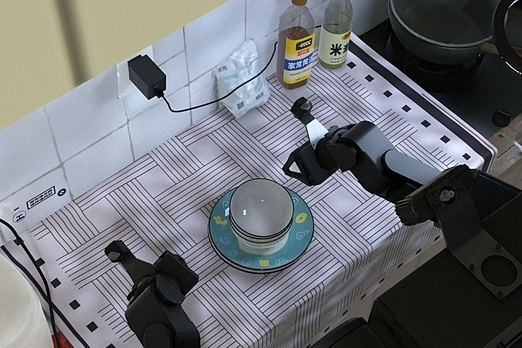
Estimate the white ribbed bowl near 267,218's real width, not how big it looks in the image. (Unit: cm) about 12 centimeters
